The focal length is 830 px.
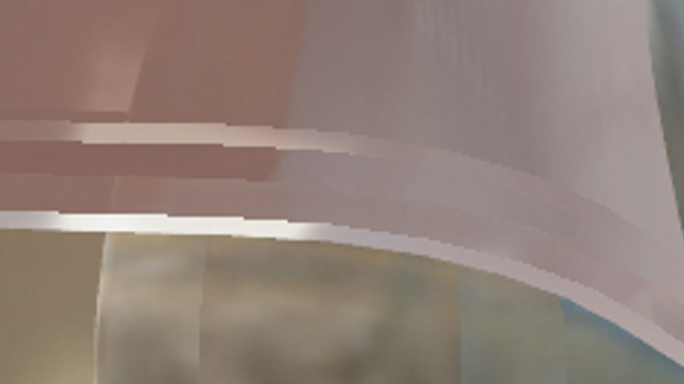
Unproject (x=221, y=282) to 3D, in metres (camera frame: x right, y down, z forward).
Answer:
(-0.009, 0.007, 0.065)

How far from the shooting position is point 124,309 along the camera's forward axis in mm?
68

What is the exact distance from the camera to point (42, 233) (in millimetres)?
163

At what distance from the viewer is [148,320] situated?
2.60 inches

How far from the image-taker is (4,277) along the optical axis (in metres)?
0.16

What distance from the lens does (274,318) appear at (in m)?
0.06

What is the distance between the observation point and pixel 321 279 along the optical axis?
0.07 metres

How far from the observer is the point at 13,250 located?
0.16 m

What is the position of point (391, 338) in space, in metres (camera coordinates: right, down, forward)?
(0.004, 0.011, 0.063)

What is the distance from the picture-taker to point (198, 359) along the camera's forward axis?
6.3cm

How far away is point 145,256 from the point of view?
69mm

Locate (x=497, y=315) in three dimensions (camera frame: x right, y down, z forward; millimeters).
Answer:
(12, 10, 64)
